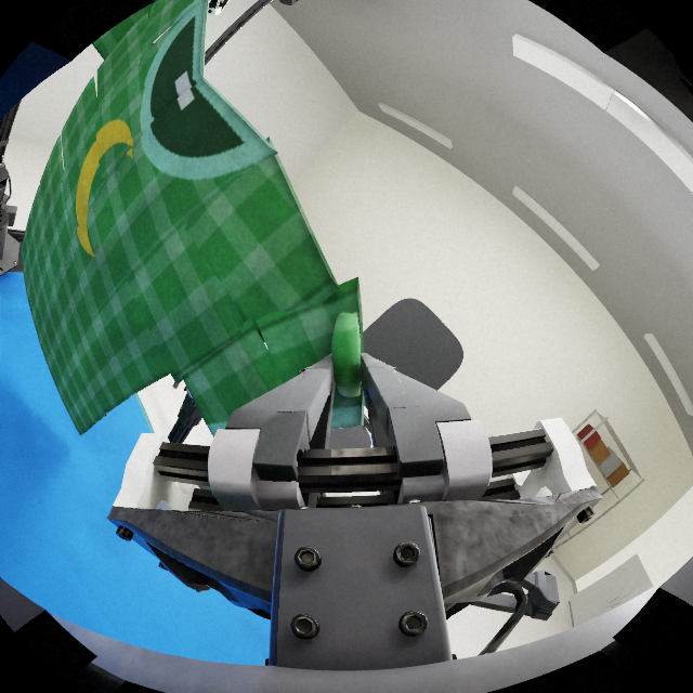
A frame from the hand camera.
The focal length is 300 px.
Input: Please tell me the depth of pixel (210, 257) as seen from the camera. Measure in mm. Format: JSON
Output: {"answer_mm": 158}
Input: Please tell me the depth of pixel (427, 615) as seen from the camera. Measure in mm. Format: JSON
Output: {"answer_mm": 31}
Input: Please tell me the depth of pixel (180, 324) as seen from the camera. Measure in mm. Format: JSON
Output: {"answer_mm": 177}
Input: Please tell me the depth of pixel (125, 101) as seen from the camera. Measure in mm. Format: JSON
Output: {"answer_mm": 135}
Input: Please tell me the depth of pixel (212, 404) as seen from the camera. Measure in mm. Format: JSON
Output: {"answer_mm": 188}
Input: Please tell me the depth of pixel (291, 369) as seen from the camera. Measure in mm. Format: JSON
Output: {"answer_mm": 165}
